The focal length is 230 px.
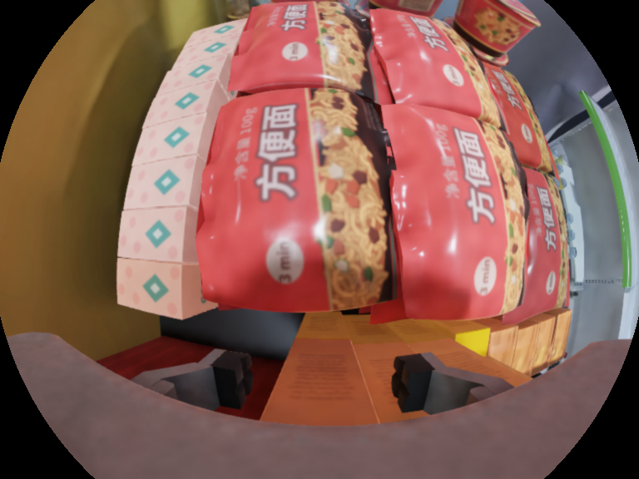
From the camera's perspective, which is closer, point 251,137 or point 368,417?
point 368,417

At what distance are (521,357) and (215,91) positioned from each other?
453 mm

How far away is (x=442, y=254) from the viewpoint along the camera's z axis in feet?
0.425

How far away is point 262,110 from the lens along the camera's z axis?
0.466 ft

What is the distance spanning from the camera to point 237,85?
159 millimetres

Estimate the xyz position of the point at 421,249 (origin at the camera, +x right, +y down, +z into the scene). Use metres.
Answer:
(0.065, 0.006, 0.135)

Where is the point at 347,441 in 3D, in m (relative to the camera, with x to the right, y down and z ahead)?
(0.004, 0.032, 0.025)

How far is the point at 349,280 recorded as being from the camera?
0.131 m

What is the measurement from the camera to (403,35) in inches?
6.01

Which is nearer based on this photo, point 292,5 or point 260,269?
point 260,269

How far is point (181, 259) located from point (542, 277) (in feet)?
1.190

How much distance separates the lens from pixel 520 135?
6.98 inches

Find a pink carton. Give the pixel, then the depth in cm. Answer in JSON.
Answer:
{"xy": [137, 229], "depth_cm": 18.1}

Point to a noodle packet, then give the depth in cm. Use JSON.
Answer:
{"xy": [475, 207], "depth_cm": 12.7}

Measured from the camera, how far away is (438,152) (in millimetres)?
135

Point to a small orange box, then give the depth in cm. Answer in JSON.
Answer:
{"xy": [561, 322], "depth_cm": 15.1}

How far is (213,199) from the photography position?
0.486 feet

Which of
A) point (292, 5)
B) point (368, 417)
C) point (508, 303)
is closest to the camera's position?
point (368, 417)

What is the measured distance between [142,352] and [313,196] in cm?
27.6

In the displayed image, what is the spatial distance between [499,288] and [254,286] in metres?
0.171
